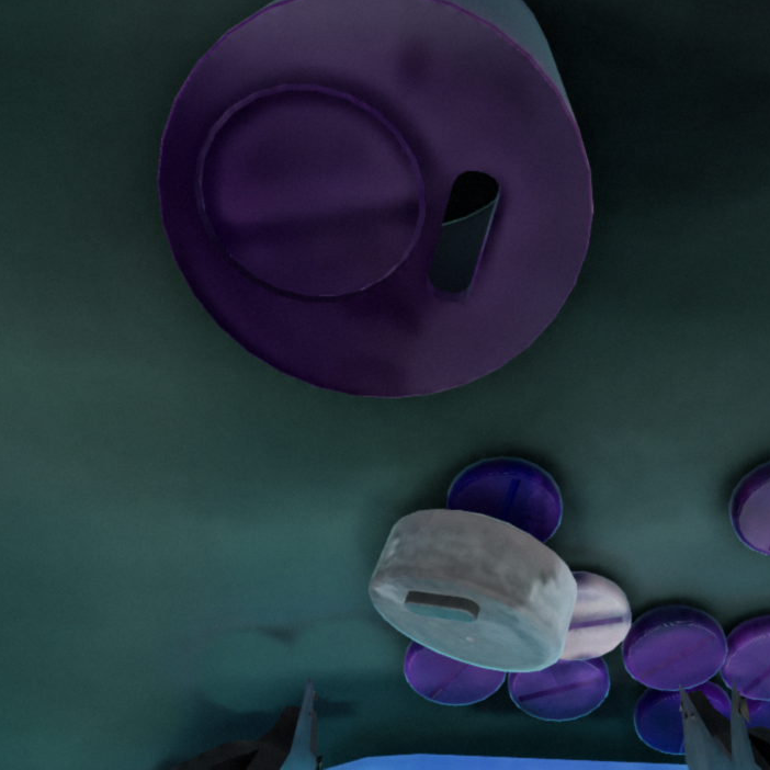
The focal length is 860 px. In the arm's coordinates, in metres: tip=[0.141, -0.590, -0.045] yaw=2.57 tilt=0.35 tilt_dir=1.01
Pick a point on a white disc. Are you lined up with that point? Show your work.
White disc: pixel (470, 596)
Where the gripper would land: (495, 522)
Gap right in the picture ≈ -0.003 m
Gap up in the picture ≈ -0.005 m
Picture right, in the arm's axes = (cos(yaw), sin(yaw)) = (cos(2.57), sin(2.57)) = (-0.841, 0.541)
Picture up, in the arm's axes = (-sin(yaw), cos(yaw)) = (-0.541, -0.841)
Move = gap right × picture right + gap up × picture up = -0.003 × (-0.841, 0.541) + (-0.005) × (-0.541, -0.841) = (0.005, 0.003) m
Goal = tip + move = (0.141, -0.590) + (0.005, 0.003) = (0.146, -0.587) m
Length of the move = √(0.005² + 0.003²) = 0.006 m
Lined up (within 0.02 m)? 0.006 < 0.02, so yes
